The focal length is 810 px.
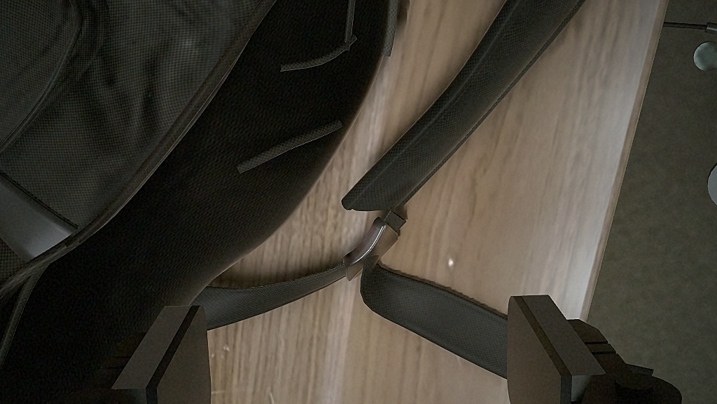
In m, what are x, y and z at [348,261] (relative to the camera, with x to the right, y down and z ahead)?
(-0.005, 0.027, 0.377)

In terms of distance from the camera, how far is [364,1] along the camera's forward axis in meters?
0.322

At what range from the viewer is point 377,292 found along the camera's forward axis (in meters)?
0.388

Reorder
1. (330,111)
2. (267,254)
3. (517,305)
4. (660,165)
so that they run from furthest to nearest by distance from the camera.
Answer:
1. (660,165)
2. (267,254)
3. (330,111)
4. (517,305)

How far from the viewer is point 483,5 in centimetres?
34.5

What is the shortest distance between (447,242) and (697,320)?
0.966m

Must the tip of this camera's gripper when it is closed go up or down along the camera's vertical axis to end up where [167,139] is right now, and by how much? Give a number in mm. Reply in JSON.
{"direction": "up", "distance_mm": 51}

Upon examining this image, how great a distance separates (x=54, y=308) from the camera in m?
0.342

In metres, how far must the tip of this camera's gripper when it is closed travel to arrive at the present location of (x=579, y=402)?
0.048

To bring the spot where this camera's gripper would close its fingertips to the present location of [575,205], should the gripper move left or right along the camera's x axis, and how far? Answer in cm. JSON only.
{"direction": "right", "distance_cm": 9.5}

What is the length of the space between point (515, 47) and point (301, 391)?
21.4 cm

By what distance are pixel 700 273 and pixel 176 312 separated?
1.178 metres

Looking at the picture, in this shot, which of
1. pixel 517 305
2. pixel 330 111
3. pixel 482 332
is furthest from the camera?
pixel 482 332

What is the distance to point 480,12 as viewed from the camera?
0.347 m

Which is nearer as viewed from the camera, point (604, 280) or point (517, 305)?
point (517, 305)

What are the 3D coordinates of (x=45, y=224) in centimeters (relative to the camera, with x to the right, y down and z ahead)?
(-12.2, 0.9, 31.8)

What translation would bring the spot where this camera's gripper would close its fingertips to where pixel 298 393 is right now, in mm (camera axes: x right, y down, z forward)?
(-32, 73, 277)

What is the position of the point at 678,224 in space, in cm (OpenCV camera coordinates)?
(46.5, 3.3, 118.5)

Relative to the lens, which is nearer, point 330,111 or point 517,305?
point 517,305

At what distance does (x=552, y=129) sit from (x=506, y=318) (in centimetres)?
9.0

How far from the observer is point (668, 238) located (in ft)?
3.920

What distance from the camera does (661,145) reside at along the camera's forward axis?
116.4 centimetres

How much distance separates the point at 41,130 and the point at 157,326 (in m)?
0.204

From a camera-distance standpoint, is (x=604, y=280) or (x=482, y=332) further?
(x=604, y=280)

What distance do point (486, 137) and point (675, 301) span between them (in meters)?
0.968

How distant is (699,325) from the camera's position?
1213 mm

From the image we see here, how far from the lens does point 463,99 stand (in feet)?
1.078
